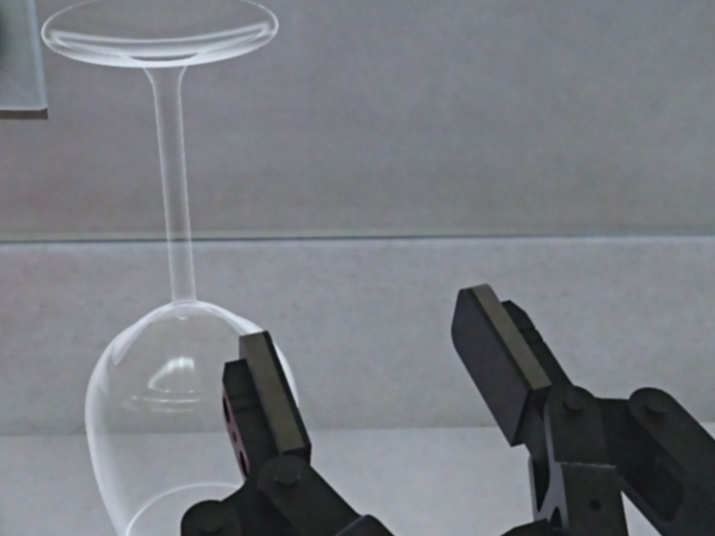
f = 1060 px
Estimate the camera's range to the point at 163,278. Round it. About 47 centimeters.
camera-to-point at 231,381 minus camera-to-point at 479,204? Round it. Close to -22 centimeters.
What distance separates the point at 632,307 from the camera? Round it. The camera is 49 centimeters from the point at 632,307.
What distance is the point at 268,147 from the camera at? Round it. The camera is 45 centimeters from the point at 268,147.
